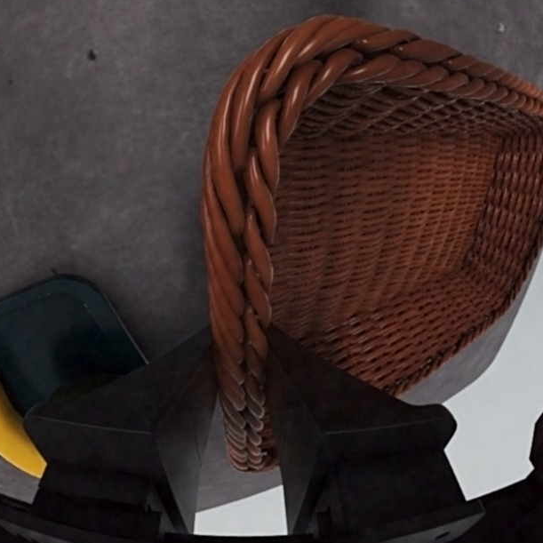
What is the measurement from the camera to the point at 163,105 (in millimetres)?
147

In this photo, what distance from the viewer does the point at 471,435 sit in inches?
21.05

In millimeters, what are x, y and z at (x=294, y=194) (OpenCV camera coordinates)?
(10, -33, 141)

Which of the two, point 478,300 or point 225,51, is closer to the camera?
point 225,51

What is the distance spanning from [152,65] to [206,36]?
0.030 metres

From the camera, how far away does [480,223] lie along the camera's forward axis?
260 mm

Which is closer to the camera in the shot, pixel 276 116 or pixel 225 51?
pixel 276 116

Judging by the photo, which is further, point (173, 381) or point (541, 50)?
point (541, 50)

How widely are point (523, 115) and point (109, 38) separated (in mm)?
223

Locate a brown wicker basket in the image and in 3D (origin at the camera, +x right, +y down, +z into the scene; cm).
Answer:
[350,329], at (5.3, 3.8, 21.7)

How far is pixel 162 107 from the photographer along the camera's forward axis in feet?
0.485

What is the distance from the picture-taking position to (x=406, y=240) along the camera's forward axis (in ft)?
0.671

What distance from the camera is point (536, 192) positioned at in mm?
219

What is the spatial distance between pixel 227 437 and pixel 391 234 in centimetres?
14.0

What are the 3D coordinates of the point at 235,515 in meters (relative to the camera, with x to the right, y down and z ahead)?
(-0.057, 0.444, 0.500)

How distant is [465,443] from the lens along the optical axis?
0.525 m

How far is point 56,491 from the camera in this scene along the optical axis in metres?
0.047

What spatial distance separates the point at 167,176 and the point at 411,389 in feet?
1.505
